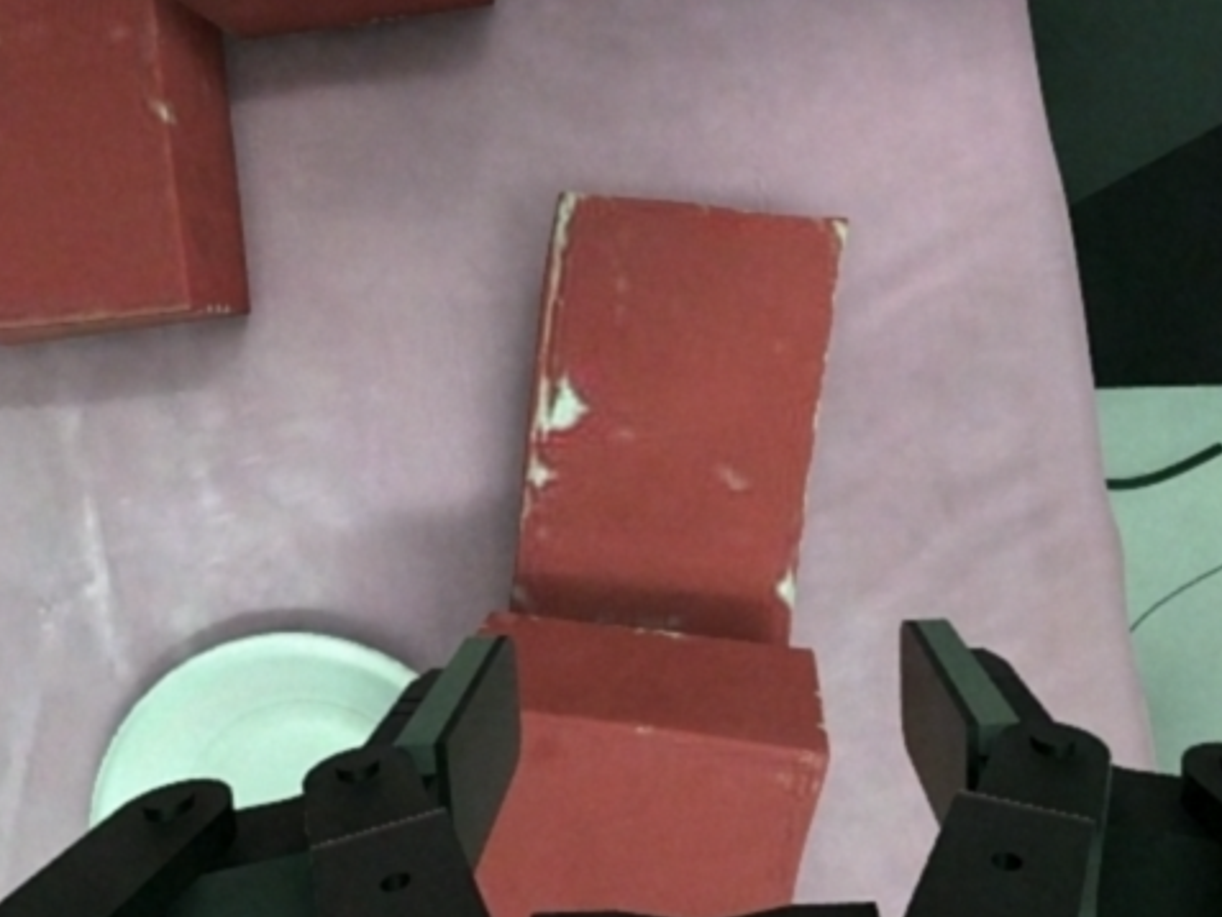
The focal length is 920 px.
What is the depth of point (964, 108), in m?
0.406
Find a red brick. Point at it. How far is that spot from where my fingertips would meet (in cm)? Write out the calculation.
Where the fingertips would meet: at (708, 687), depth ≈ 14.8 cm
Red brick: at (675, 508), depth ≈ 35.5 cm
Ahead = object depth - fingertip depth = 35.5 - 14.8 = 20.7 cm
Right of the fingertips ≈ -1.1 cm
Down from the fingertips ≈ -0.5 cm
Distance = √(ahead² + right² + down²) = √(20.7² + (-1.1)² + (-0.5)²) = 20.7 cm
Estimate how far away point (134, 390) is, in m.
0.413
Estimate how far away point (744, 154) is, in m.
0.408
